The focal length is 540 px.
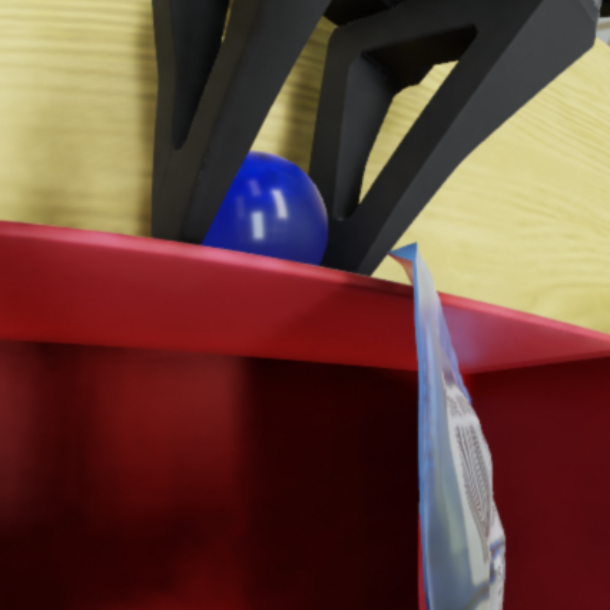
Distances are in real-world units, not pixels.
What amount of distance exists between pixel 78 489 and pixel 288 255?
0.070m

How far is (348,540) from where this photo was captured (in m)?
0.138

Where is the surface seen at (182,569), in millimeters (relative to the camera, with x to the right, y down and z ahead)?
(-31, 61, 115)

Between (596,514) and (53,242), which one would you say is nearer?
(53,242)

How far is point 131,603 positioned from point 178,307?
73 mm

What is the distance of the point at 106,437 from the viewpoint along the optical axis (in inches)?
4.53

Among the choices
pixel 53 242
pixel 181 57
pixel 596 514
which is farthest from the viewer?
pixel 596 514

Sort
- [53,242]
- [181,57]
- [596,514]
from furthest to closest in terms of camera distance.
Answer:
[596,514]
[181,57]
[53,242]

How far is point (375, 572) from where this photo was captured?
0.460 feet

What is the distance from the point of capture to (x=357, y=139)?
4.58 inches

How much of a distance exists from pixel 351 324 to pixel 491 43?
0.059 meters

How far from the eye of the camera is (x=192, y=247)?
0.205 ft

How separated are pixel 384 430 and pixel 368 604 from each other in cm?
5.2

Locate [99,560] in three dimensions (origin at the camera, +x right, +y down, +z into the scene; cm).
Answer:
(-4.9, 5.5, 10.7)

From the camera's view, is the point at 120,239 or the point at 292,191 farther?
the point at 292,191

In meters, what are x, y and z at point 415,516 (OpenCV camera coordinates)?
(0.033, 0.063, 0.151)

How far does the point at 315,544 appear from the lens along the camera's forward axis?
13.3cm

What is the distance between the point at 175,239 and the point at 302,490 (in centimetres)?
8.2

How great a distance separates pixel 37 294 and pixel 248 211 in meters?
0.035

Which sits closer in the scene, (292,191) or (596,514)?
(292,191)

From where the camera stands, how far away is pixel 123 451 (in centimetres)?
11.6

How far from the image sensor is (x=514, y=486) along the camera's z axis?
0.144m

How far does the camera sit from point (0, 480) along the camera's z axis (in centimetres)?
10.1
